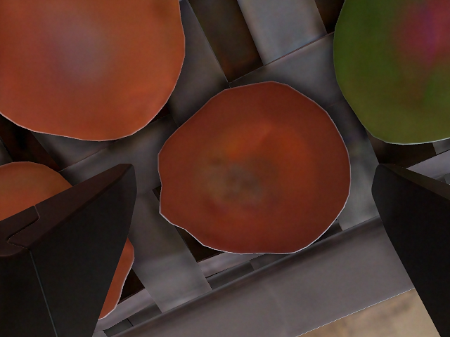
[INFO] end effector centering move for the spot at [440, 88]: 2.1 inches to the right, 1.1 inches up.
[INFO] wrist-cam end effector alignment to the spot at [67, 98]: 2.2 inches to the left, 1.0 inches up.
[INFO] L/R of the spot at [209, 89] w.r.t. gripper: Left.
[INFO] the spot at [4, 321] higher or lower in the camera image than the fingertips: Lower.
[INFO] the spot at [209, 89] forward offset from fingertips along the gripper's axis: 0.5 inches.
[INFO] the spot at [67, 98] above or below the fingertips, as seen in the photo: Above.
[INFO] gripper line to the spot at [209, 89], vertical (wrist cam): 1.0 inches up.
